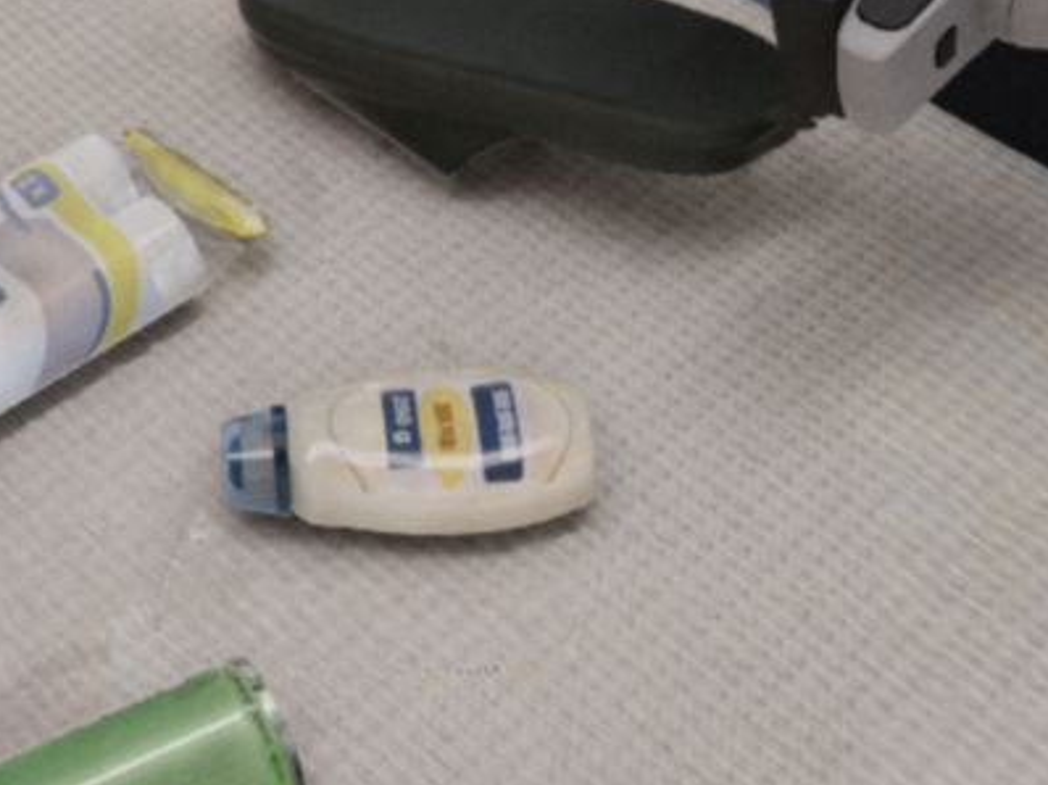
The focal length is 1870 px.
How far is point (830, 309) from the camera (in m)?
0.81
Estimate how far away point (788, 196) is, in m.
0.85
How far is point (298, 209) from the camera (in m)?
0.85
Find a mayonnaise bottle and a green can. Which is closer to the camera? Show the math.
Mayonnaise bottle: pixel (451, 441), depth: about 71.6 cm
Green can: pixel (172, 757), depth: about 62.1 cm
Compare the depths: 62.1 < 71.6
Closer: green can
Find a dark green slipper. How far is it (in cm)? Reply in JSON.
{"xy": [659, 72], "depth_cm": 78.5}
